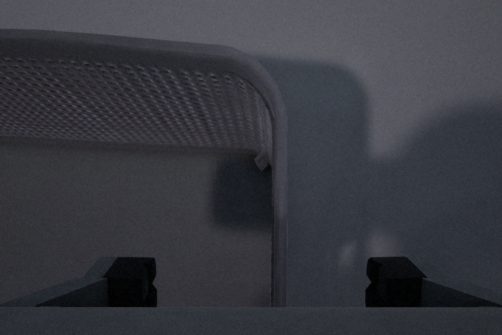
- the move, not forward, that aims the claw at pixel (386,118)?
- 75 mm to the right and 38 mm up
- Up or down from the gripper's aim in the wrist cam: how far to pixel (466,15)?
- 95 mm up
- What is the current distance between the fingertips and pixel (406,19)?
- 194 mm
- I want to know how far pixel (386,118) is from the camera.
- 250 mm
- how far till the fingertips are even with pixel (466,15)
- 141 mm
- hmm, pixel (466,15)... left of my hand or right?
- right
